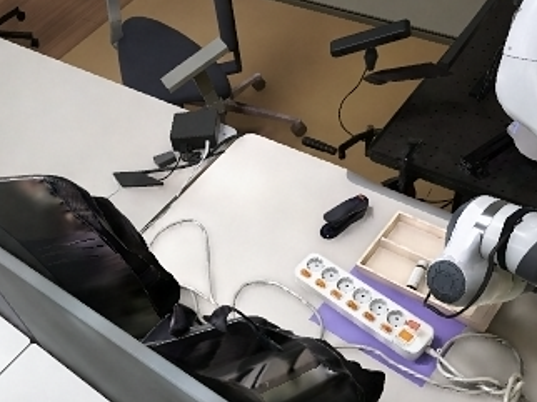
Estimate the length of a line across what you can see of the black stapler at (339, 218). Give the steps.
Real size ~ 13.1 cm
Edges: (320, 231), (368, 199)
Apparent size = sqrt((368 - 320)**2 + (231 - 199)**2) = 58 px
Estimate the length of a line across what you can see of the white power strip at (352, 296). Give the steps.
Real size ~ 33.9 cm
Edges: (302, 261), (438, 356)
Apparent size = sqrt((438 - 302)**2 + (356 - 261)**2) = 166 px
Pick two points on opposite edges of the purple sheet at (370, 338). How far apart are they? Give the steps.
Real size ~ 24.6 cm
Edges: (320, 314), (433, 370)
Apparent size = sqrt((433 - 320)**2 + (370 - 314)**2) = 126 px
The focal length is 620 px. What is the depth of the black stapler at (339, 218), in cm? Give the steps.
Distance from the camera = focal length * real size / apparent size = 620 * 13.1 / 58 = 140.0 cm
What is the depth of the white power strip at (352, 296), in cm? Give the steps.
Distance from the camera = focal length * real size / apparent size = 620 * 33.9 / 166 = 126.6 cm
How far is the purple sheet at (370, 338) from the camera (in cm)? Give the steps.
Distance from the camera = focal length * real size / apparent size = 620 * 24.6 / 126 = 121.0 cm
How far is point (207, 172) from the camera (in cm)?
166.6
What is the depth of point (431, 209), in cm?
144.5
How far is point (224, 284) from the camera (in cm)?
143.3
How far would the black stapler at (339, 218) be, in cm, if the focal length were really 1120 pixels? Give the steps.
Distance from the camera = focal length * real size / apparent size = 1120 * 13.1 / 58 = 253.0 cm
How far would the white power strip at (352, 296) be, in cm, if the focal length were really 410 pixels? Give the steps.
Distance from the camera = focal length * real size / apparent size = 410 * 33.9 / 166 = 83.7 cm
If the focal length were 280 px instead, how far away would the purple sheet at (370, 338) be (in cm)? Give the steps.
Distance from the camera = focal length * real size / apparent size = 280 * 24.6 / 126 = 54.7 cm
